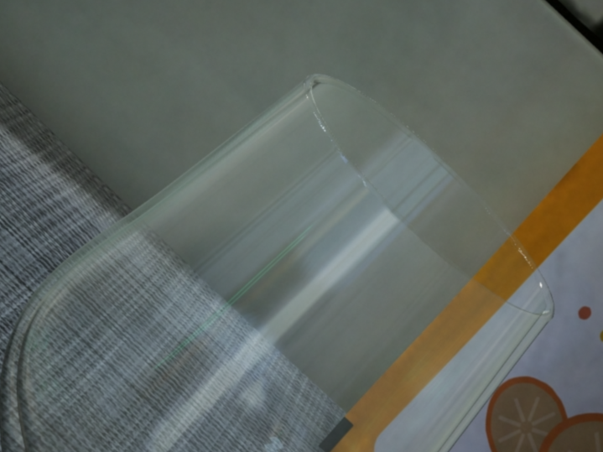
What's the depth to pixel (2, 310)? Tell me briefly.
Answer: Along the camera's viewing axis, pixel (2, 310) is 41.3 centimetres out.
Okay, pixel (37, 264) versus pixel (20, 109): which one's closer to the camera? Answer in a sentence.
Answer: Between pixel (37, 264) and pixel (20, 109), the one that comes first in depth is pixel (37, 264).
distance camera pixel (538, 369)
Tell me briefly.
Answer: The depth at pixel (538, 369) is 45.7 centimetres.
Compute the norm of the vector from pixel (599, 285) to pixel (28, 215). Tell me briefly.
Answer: The distance from pixel (599, 285) to pixel (28, 215) is 16.1 centimetres.
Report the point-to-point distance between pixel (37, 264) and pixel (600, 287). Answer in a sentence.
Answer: Measured point to point, pixel (37, 264) and pixel (600, 287) are 15.4 centimetres apart.
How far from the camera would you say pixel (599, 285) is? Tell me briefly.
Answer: The distance from the camera to pixel (599, 285) is 45.7 centimetres.
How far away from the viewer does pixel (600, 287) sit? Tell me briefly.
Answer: The depth of pixel (600, 287) is 45.7 centimetres.
